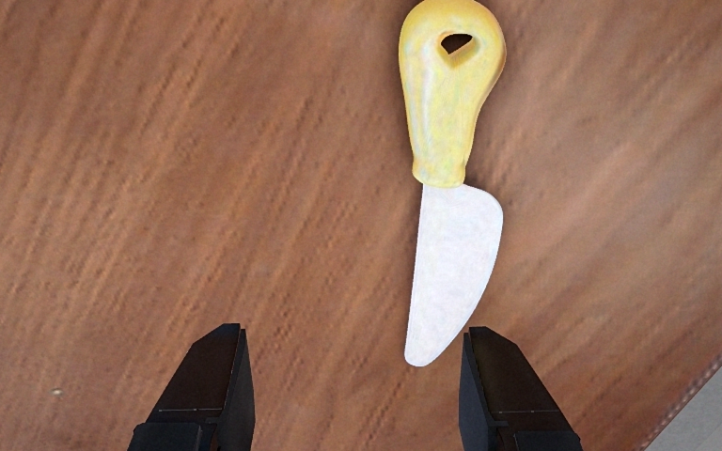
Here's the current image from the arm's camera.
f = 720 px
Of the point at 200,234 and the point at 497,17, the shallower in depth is the point at 497,17.
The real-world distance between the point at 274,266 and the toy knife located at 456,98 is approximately 82 millimeters.
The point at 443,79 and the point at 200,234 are 91 millimeters apart.
